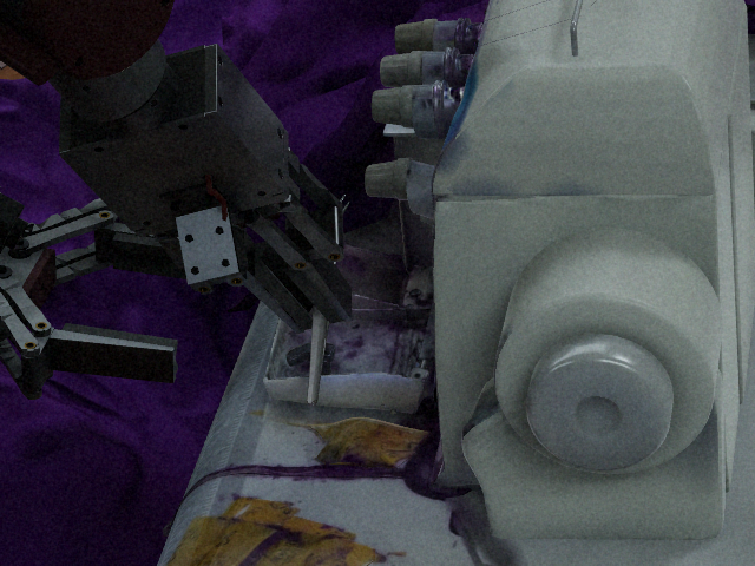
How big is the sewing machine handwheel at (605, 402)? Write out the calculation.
Actual span ≈ 6.6 cm
Opposite edges: (527, 391), (672, 412)
Apparent span = √((672 − 527)² + (412 − 391)²) = 147 px
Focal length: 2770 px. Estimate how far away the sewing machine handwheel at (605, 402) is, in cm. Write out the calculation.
Distance from the camera = focal length × actual span ÷ apparent span = 2770 × 6.6 ÷ 147 = 124.4 cm
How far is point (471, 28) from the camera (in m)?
1.40
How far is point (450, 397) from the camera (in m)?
1.35
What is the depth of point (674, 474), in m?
1.32
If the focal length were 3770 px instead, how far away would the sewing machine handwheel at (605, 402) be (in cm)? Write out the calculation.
Distance from the camera = focal length × actual span ÷ apparent span = 3770 × 6.6 ÷ 147 = 169.3 cm
